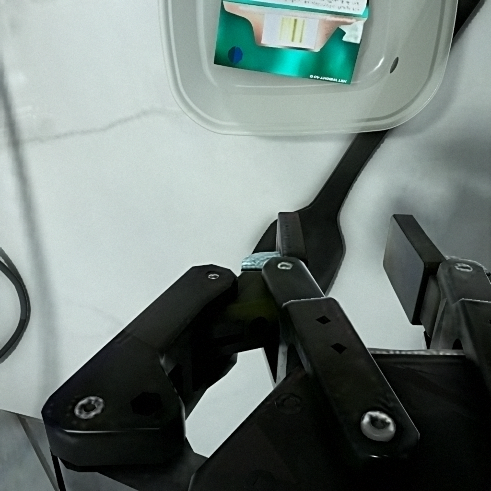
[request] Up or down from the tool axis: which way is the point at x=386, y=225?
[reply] In gripper coordinates, the vertical direction toward the point at x=386, y=225 is down.
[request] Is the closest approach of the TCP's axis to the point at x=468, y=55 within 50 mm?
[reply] nope
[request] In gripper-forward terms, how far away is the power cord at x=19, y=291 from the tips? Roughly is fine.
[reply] It's 19 cm.
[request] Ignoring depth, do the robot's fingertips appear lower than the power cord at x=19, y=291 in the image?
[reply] Nope.
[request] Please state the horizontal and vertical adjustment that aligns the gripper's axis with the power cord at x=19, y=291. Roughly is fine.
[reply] The gripper should go 23 cm left and 15 cm down.
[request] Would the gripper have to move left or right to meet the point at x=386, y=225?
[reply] Right, no doubt.
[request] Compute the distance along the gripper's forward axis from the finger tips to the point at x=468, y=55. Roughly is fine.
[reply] Approx. 19 cm.
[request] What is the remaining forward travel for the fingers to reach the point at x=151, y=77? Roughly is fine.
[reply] It's 19 cm.
